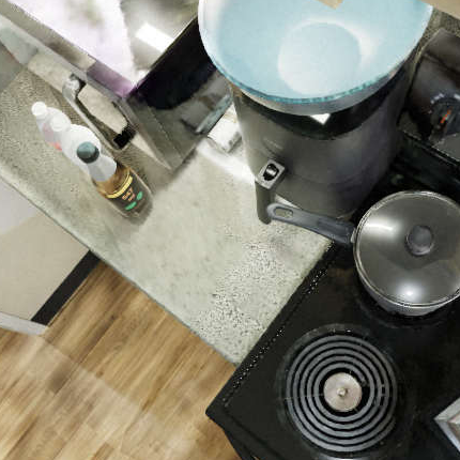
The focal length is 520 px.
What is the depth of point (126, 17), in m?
0.865
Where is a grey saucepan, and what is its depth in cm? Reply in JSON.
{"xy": [345, 238], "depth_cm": 85.6}
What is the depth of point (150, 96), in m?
0.872
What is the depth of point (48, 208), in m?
1.118
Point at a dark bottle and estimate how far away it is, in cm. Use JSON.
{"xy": [118, 178], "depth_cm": 96.0}
